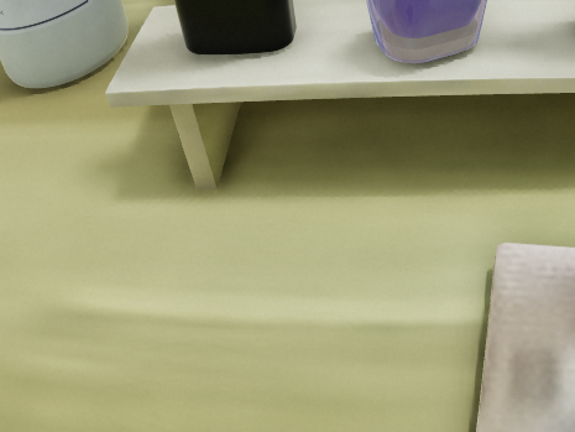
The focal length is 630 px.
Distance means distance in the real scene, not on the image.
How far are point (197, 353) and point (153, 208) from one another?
5.7cm

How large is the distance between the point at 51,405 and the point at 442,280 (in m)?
0.11

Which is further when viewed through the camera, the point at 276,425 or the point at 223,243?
the point at 223,243

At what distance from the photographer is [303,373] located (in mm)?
156

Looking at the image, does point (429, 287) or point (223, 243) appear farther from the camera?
point (223, 243)

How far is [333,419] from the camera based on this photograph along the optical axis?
146mm

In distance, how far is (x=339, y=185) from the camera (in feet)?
0.65

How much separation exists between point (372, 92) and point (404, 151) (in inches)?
1.64

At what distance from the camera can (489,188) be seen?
0.610 ft

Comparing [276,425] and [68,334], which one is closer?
[276,425]

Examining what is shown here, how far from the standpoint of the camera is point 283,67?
0.17 metres

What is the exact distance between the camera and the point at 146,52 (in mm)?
190

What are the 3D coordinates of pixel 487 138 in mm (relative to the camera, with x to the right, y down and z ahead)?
(66, -26, 201)

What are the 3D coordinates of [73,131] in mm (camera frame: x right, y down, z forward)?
(-84, -30, 237)

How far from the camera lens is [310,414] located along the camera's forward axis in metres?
0.15

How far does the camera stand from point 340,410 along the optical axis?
0.483ft

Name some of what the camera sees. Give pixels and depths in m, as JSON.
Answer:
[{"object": "purple nail polish bottle", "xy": [428, 12], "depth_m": 0.150}]

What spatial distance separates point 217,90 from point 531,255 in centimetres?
9.6
